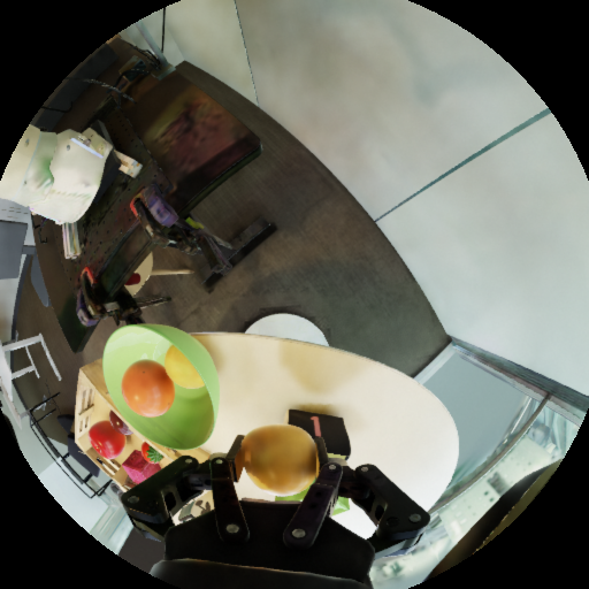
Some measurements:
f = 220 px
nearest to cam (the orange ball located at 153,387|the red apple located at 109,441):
The orange ball
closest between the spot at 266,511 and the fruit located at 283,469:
The spot at 266,511
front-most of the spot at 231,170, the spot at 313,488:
The spot at 313,488
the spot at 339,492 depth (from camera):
88 millimetres
